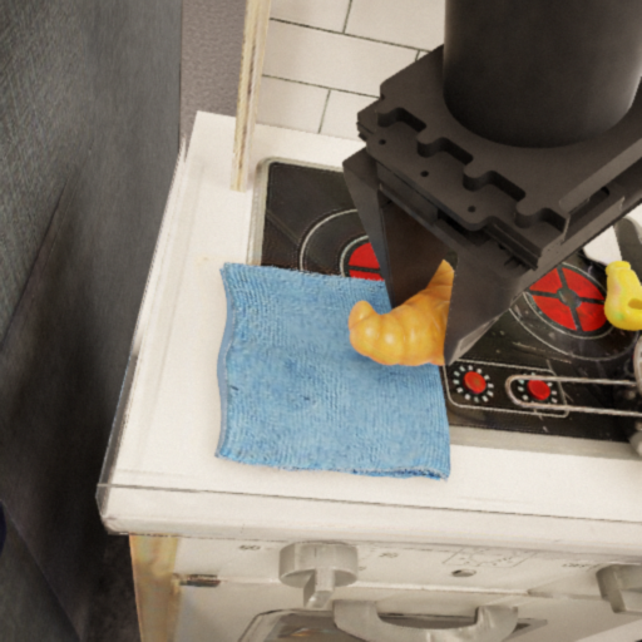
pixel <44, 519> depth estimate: 0.469m
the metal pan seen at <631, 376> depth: 0.309m
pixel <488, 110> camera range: 0.168m
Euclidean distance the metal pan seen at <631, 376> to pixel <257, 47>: 0.254m
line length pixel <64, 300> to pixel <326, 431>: 0.278m
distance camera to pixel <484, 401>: 0.306m
